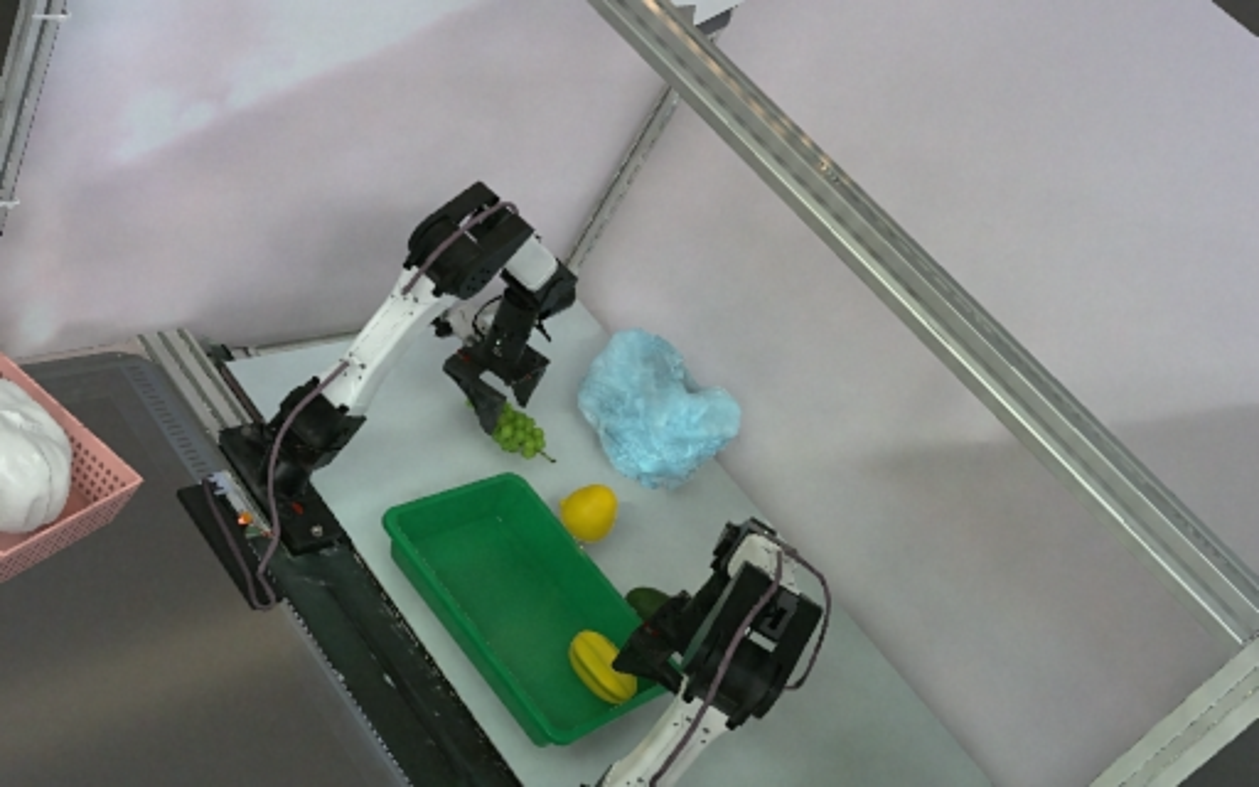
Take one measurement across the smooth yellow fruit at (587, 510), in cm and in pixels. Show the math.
Real size: about 8.0 cm
Endpoints: (587, 486), (587, 543)
Size in pixels = 543 - 486 = 57 px
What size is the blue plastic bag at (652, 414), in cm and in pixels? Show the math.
Real size: about 23.3 cm
Endpoints: (592, 363), (705, 459)
Size in pixels = sqrt((705 - 592)^2 + (459 - 363)^2) = 148 px
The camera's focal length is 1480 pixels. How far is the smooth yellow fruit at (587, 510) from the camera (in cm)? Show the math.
Depth = focal length * real size / size in pixels = 1480 * 8.0 / 57 = 207.7 cm
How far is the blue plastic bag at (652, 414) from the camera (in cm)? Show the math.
Depth = focal length * real size / size in pixels = 1480 * 23.3 / 148 = 233.0 cm
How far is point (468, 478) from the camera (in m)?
2.093
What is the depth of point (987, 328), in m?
0.856
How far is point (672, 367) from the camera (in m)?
2.314
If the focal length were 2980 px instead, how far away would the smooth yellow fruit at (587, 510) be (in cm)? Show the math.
Depth = focal length * real size / size in pixels = 2980 * 8.0 / 57 = 418.2 cm
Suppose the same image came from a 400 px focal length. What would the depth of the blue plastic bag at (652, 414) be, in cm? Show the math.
Depth = focal length * real size / size in pixels = 400 * 23.3 / 148 = 63.0 cm
